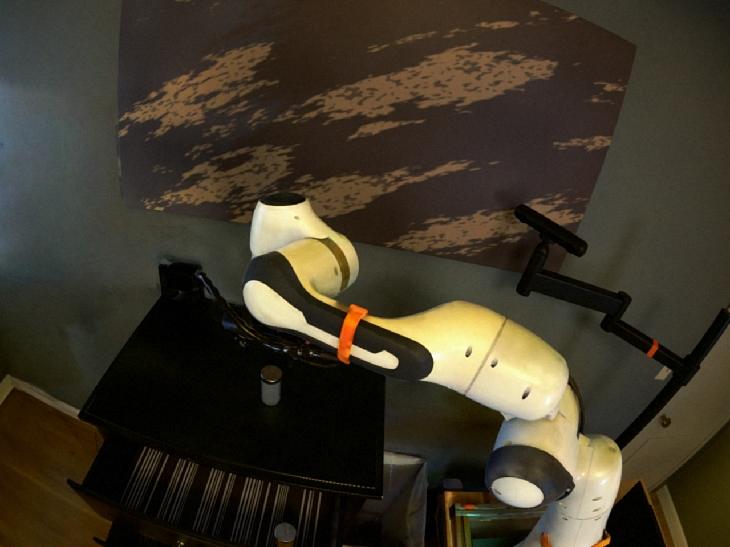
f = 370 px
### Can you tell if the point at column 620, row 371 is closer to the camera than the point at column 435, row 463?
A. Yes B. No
A.

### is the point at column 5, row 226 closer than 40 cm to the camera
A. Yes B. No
B.

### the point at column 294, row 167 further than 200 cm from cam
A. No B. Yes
A.

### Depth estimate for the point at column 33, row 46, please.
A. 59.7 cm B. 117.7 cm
A.

